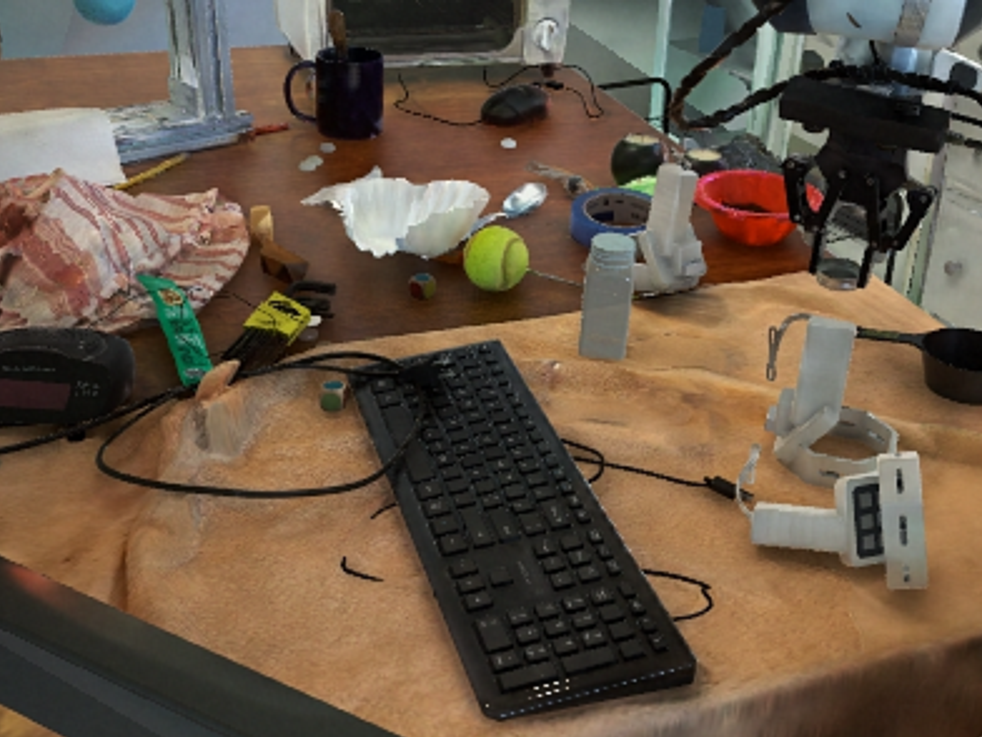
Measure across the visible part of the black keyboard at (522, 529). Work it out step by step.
Physical size ≈ 14.1 cm
Edges: (423, 570), (598, 499)
Apparent size = √((598 − 423)² + (570 − 499)²) = 189 px
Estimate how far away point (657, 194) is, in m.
1.417
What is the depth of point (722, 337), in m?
1.349
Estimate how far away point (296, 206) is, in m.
1.578
